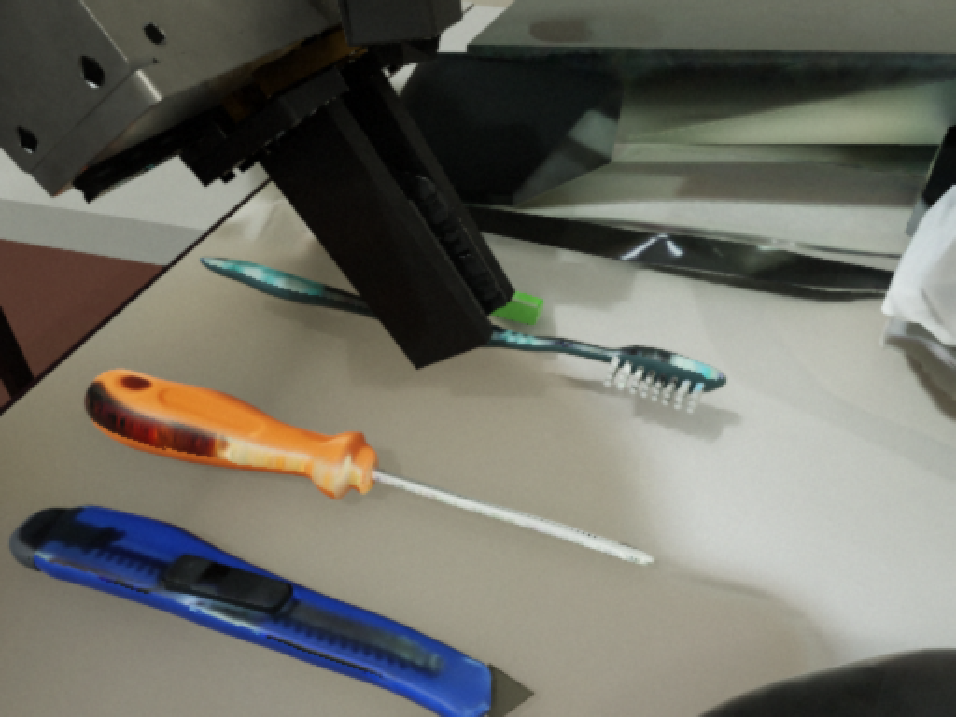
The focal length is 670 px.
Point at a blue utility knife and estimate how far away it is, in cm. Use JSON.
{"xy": [167, 549], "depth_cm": 16.8}
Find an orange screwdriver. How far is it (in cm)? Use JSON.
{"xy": [281, 447], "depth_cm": 19.1}
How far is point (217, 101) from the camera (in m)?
0.167
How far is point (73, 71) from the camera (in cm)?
12.1
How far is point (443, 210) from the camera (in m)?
0.202
